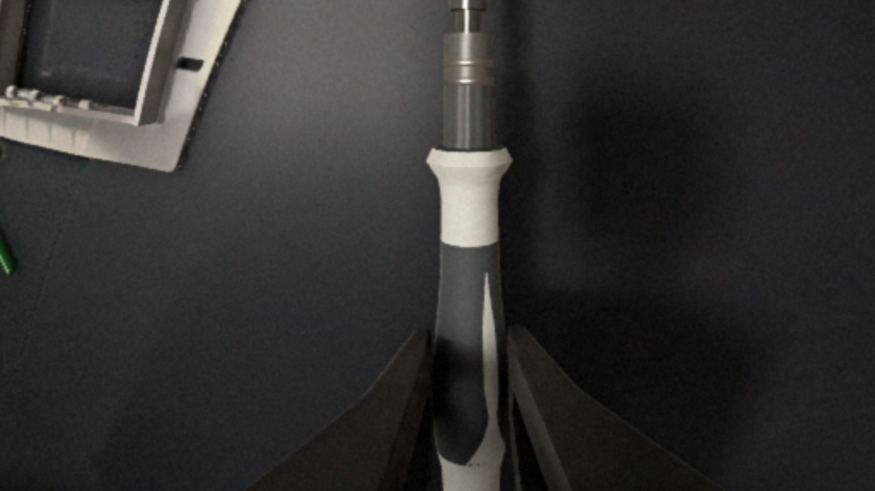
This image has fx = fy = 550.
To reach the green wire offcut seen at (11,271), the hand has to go left.
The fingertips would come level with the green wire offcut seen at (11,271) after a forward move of 4 cm.
